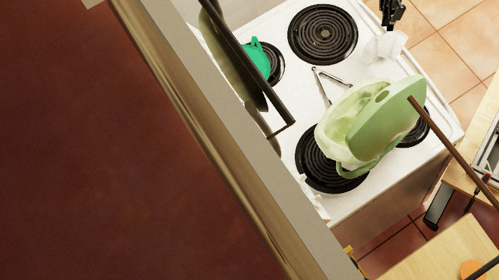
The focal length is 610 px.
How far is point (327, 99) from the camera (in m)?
2.014
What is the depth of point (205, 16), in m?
1.075
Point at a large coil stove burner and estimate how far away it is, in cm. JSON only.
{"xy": [326, 32], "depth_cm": 212.0}
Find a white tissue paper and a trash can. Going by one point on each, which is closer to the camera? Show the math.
White tissue paper: pixel (374, 51), depth ≈ 209.8 cm
Trash can: pixel (361, 138), depth ≈ 157.2 cm
Depths: 157.2 < 209.8
Closer: trash can
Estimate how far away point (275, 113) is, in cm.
201.9
